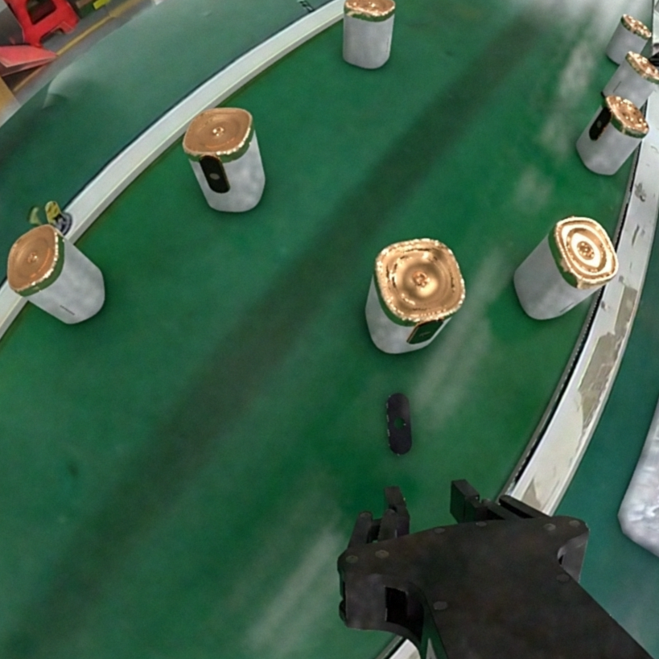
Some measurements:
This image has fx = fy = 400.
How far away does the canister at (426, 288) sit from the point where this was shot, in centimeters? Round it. 22 centimeters
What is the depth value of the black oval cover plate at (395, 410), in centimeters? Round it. 27 centimeters
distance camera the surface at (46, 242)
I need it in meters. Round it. 0.23 meters
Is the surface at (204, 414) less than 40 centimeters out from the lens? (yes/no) Yes
